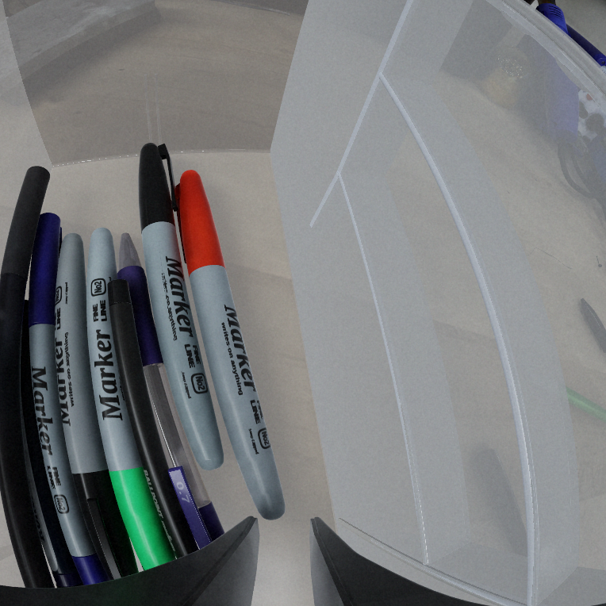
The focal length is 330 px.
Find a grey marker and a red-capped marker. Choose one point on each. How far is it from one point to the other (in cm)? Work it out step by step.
Grey marker: pixel (200, 433), depth ≈ 9.2 cm
Red-capped marker: pixel (243, 413), depth ≈ 9.6 cm
Difference across the image ≈ 1.4 cm
Depth difference = 9.6 - 9.2 = 0.4 cm
Distance = sqrt(difference across the image^2 + depth difference^2) = sqrt(1.4^2 + 0.4^2) = 1.5 cm
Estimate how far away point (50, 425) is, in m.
0.080
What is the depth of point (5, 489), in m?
0.061
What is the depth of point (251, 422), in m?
0.095
